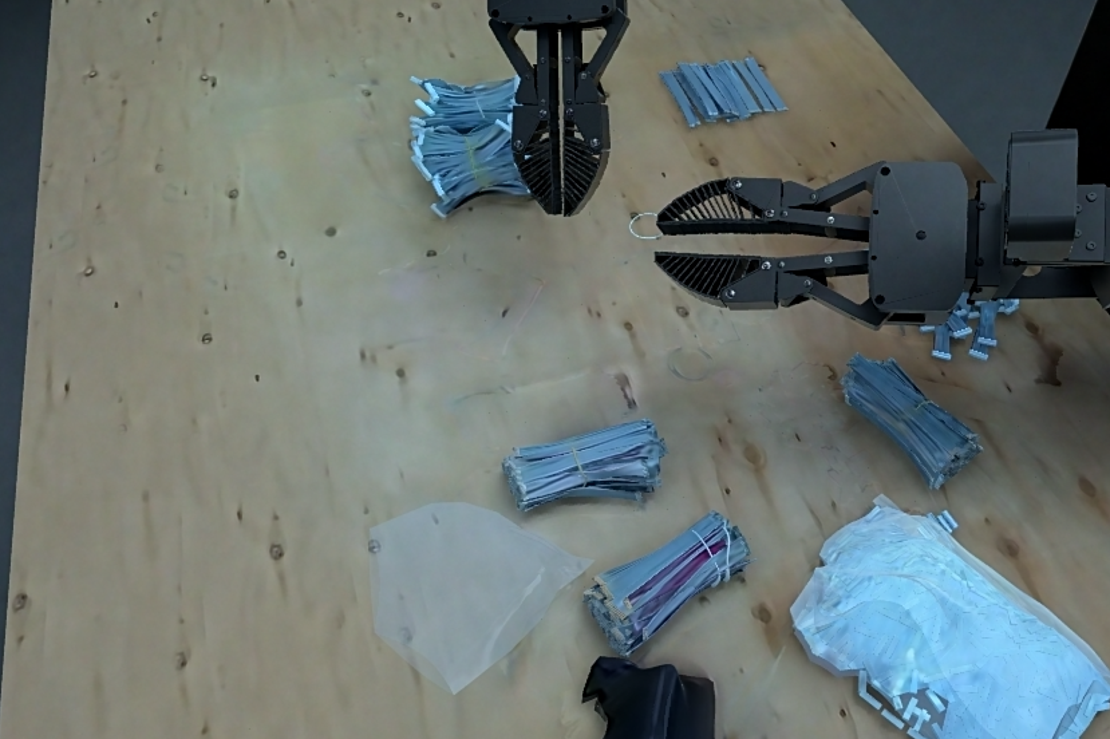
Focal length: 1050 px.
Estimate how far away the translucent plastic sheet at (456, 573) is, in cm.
65.8
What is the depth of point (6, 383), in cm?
171.5
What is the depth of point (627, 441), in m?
0.68
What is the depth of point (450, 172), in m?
0.87
